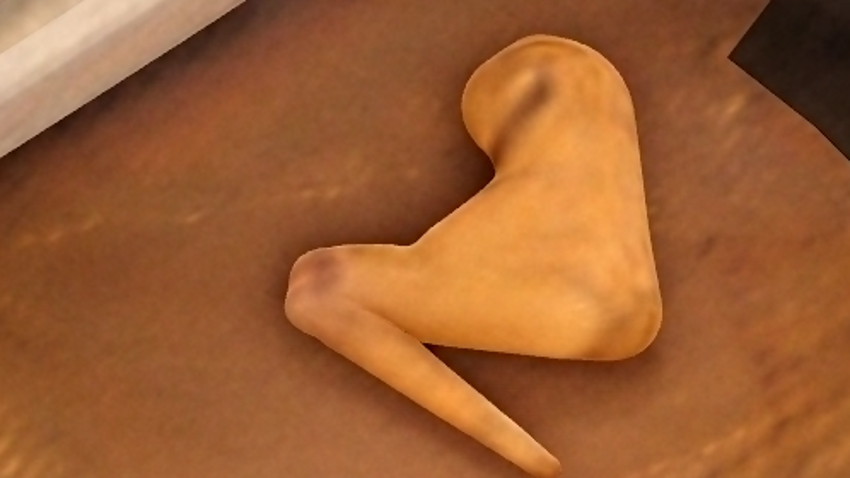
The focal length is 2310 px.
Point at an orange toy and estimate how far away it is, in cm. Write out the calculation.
Location: (562, 221)
Opposite edges: (408, 397), (624, 83)
Span in the image = sqrt((624 - 408)**2 + (397 - 83)**2) = 381 px
Physical span ~ 6.1 cm
Distance from the camera = focal length * physical span / span in the image = 2310 * 6.1 / 381 = 37.0 cm
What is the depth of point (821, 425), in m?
0.368
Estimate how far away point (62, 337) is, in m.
0.374
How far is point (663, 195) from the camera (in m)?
0.385
